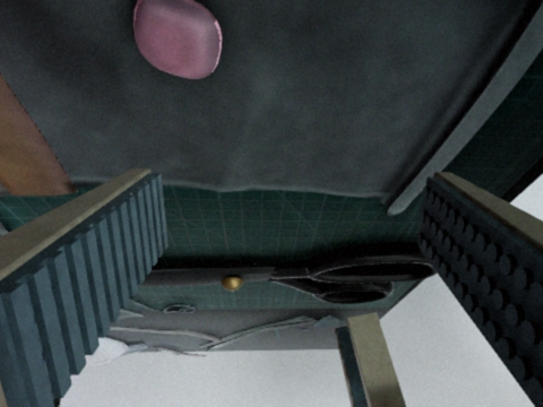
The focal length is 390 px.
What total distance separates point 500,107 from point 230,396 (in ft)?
2.064

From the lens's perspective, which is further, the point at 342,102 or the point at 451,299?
the point at 451,299

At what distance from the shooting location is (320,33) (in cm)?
10.8

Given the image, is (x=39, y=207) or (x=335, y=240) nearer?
(x=39, y=207)

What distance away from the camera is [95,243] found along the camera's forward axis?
0.063 meters

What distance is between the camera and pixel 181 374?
2.129ft

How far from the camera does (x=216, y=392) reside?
0.638 m

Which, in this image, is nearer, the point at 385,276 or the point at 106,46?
the point at 106,46

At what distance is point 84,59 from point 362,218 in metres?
0.144

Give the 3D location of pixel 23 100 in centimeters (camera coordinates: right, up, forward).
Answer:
(-7.9, 3.3, 13.0)

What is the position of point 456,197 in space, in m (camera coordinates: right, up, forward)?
(0.038, 0.001, 0.076)

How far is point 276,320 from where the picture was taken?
15.13 inches

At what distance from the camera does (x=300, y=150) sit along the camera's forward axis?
0.152 meters

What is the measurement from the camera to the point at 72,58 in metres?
0.117

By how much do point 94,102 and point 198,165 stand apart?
0.044m

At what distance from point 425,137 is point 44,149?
142 mm

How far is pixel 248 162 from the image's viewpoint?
15.8cm
